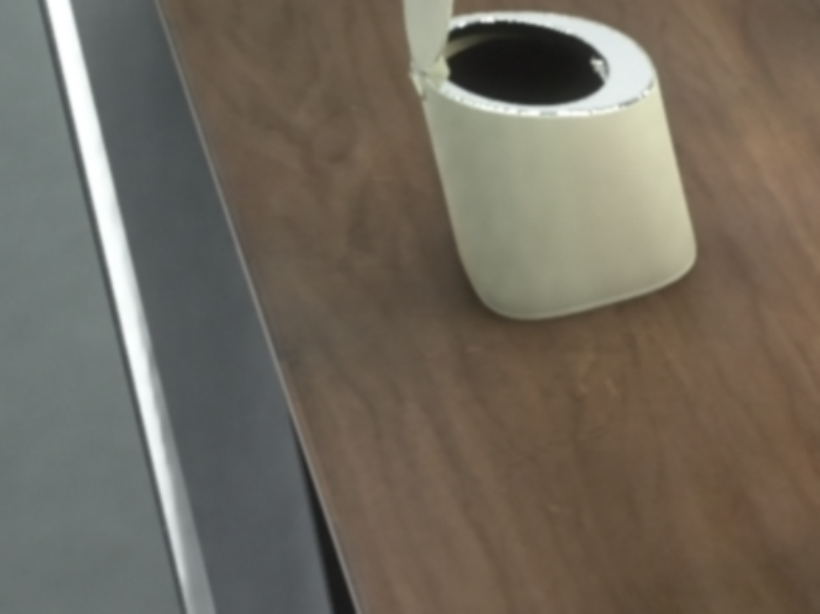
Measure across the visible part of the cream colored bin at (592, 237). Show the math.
Actual span ≈ 14.2 cm
Edge pixels: (427, 122), (650, 60)
Apparent span = √((650 - 427)² + (122 - 60)²) = 231 px
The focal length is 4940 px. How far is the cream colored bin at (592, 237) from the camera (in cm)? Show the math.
Depth = focal length · actual span / apparent span = 4940 · 14.2 / 231 = 303.7 cm
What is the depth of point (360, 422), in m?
2.888
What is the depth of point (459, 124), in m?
2.885
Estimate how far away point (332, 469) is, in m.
2.855
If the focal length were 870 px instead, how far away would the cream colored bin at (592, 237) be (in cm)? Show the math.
Depth = focal length · actual span / apparent span = 870 · 14.2 / 231 = 53.5 cm
